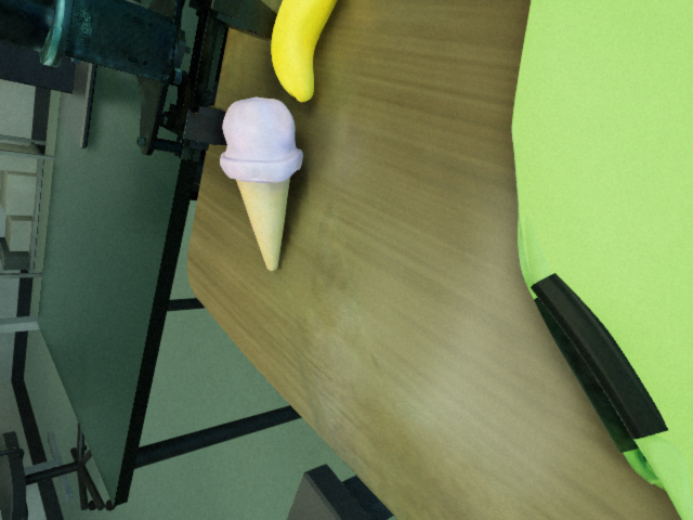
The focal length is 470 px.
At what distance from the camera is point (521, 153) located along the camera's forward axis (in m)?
0.143

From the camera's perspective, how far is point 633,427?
12.0 cm

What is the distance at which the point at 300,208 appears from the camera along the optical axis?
25.1cm

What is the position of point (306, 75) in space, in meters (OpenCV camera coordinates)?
(-0.019, -0.091, 0.230)

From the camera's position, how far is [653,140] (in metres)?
0.118

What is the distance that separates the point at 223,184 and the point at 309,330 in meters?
0.124

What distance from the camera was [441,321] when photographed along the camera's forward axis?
18.6 cm

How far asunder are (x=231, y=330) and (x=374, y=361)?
4.98 inches

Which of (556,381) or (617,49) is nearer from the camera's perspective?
(617,49)

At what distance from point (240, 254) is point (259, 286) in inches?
1.12

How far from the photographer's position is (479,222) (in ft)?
0.569

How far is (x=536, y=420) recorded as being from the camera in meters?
0.159

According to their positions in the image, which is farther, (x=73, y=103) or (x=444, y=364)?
(x=73, y=103)

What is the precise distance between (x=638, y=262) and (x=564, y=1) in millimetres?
77

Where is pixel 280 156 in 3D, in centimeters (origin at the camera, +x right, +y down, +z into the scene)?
(-3.2, -5.0, 22.8)

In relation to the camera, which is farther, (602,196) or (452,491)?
(452,491)

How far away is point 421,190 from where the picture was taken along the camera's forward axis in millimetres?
192
